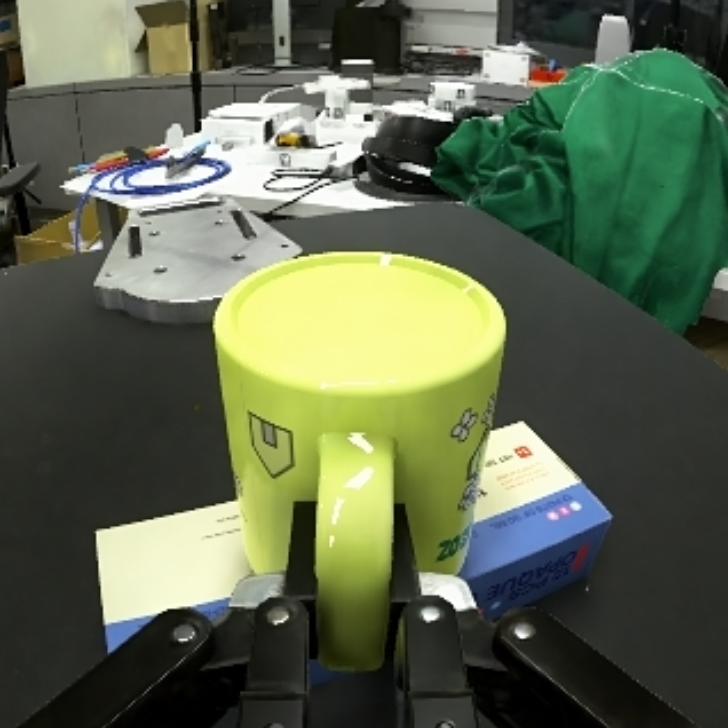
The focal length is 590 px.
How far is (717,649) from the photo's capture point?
0.212 metres

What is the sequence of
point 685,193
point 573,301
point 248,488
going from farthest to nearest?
point 685,193 → point 573,301 → point 248,488

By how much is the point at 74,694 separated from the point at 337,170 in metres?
0.847

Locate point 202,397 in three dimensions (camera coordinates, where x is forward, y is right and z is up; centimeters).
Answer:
(36.9, -10.3, -2.2)

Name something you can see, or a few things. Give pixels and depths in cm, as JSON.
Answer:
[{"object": "yellow green mug", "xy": [413, 388], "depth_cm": 13.7}, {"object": "silver metal mounting plate", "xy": [168, 268], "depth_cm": 48.9}]

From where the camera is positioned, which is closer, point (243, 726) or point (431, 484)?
point (243, 726)

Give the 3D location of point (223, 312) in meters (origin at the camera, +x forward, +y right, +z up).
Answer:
(0.164, -0.040, 0.014)

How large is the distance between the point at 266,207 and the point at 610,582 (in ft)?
2.285

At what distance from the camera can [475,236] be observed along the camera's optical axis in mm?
612

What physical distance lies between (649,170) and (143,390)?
0.595 meters

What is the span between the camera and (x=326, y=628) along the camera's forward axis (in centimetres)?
12.7

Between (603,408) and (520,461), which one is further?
(603,408)

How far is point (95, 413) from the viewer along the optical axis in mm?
351

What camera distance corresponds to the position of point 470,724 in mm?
83

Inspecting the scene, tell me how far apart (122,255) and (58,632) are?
0.384 meters

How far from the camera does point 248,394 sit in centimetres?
14.8

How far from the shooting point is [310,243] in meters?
0.590

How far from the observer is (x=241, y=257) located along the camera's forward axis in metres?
0.515
